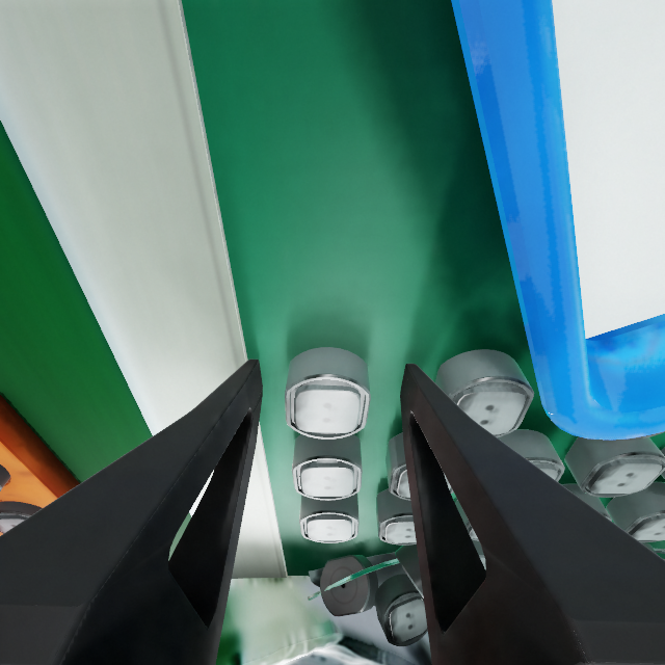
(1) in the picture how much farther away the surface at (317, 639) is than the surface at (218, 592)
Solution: about 8.0 centimetres
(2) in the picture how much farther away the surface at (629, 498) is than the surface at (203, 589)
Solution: about 6.7 centimetres
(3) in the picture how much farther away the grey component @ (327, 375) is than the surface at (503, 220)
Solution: about 3.5 centimetres
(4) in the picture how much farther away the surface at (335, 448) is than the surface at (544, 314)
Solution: about 5.2 centimetres
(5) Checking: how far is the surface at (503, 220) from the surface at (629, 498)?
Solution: about 15.5 centimetres
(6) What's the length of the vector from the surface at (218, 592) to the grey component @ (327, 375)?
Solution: about 5.5 centimetres
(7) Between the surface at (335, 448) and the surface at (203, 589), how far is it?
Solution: about 5.3 centimetres
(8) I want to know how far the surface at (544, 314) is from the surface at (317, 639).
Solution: about 17.5 centimetres
